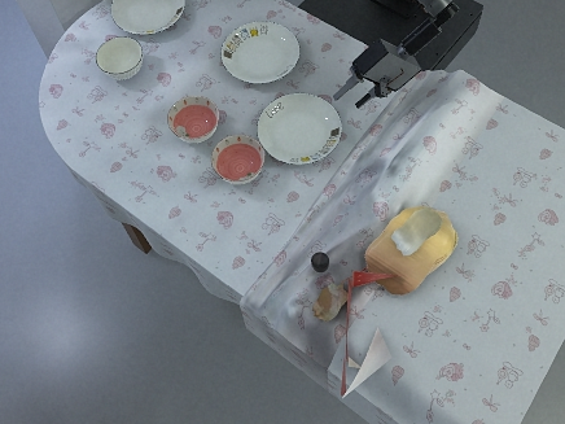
Which lies at a shorter distance from the camera: the yellow pack near (424, 257) or the pink strawberry bowl near (198, 119)?
yellow pack
I'd like the distance from the camera to the red folded strip near (360, 278). In feet, please. Just the number.
4.4
How much distance separates the camera from the surface at (306, 284)? In feet, please. Just the number.
4.6
The white cartoon plate near (136, 14) or the white patterned tablecloth near (389, 164), farther from camera?
white cartoon plate
What depth would a depth sensor at the camera report for the surface at (334, 179)? In feet, please. Just the number.
5.2
